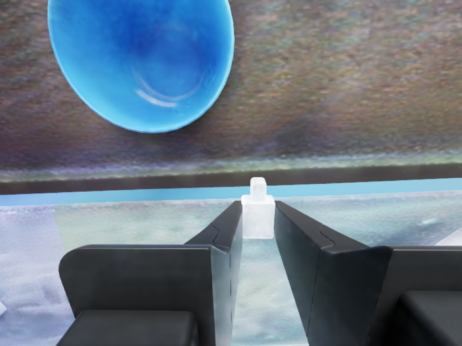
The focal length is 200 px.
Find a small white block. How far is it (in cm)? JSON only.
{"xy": [252, 216], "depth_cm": 10.2}
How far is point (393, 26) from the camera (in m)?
0.139
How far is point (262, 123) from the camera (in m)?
0.157
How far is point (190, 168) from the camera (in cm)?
16.7
